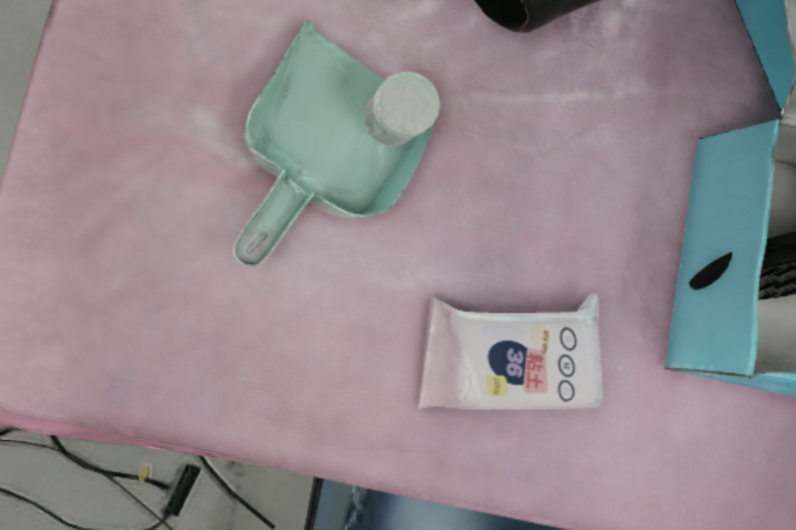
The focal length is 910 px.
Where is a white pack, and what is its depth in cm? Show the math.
Pixel: (566, 356)
Edge pixels: (424, 355), (600, 350)
Size in pixels = sqrt((600 - 424)^2 + (355 - 350)^2) = 176 px
Physical size: about 13.2 cm
Distance = focal length * physical size / size in pixels = 910 * 13.2 / 176 = 68.2 cm
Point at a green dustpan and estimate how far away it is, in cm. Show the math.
Pixel: (318, 122)
Edge pixels: (246, 123), (386, 210)
Size in pixels = sqrt((386 - 246)^2 + (210 - 123)^2) = 165 px
Physical size: about 12.7 cm
Distance = focal length * physical size / size in pixels = 910 * 12.7 / 165 = 70.0 cm
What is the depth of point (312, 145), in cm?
72.9
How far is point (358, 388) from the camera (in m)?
0.713
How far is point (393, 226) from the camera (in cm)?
73.3
